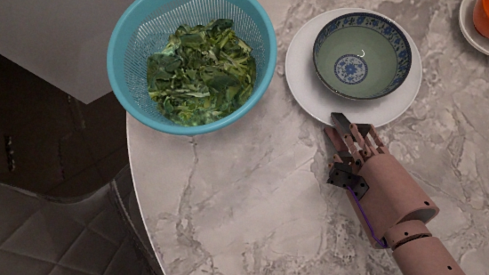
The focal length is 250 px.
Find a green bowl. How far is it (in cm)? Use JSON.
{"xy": [350, 47], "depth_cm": 45.0}
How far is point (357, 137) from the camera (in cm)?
33.6
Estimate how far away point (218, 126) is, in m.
0.36
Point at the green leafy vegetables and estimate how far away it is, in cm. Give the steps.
Position in the image: (197, 66)
Opposite edges: (146, 81), (256, 64)
Size in the image = √((256 − 146)² + (81 − 64)²) = 111 px
Real size ≈ 20.1 cm
Depth = focal length × real size / size in the image = 250 × 20.1 / 111 = 45.3 cm
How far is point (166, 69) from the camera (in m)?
0.43
